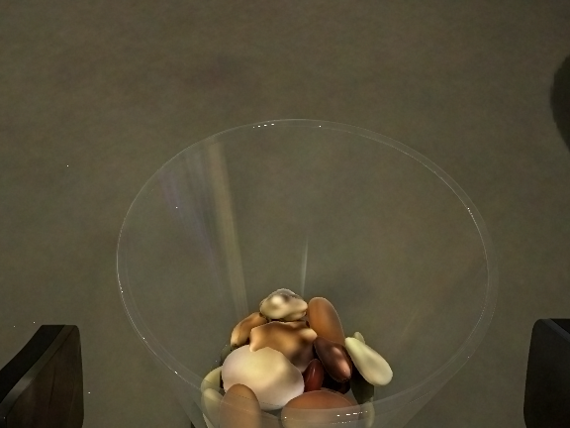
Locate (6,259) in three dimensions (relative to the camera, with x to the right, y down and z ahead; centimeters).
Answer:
(-10.0, 1.6, 22.8)

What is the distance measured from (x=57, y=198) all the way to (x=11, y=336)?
62mm

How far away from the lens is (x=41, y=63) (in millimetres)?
306

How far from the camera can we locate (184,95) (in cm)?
29.3

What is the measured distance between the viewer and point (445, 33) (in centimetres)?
33.4

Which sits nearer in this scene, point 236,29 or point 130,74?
point 130,74

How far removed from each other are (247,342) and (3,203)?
12.3 cm

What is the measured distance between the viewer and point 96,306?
0.708 ft

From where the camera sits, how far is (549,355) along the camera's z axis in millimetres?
116

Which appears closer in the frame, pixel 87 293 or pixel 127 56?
pixel 87 293

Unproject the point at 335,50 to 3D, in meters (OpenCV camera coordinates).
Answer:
(0.025, -0.082, 0.321)

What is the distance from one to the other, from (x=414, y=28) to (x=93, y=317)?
223 mm

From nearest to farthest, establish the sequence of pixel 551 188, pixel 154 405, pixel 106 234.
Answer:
pixel 154 405
pixel 106 234
pixel 551 188

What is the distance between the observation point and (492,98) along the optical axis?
0.299m

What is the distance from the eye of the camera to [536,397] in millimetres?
121

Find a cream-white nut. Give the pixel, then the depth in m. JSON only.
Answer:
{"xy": [278, 386], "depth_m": 0.165}

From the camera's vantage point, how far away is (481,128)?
0.934ft

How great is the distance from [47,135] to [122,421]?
0.137 metres
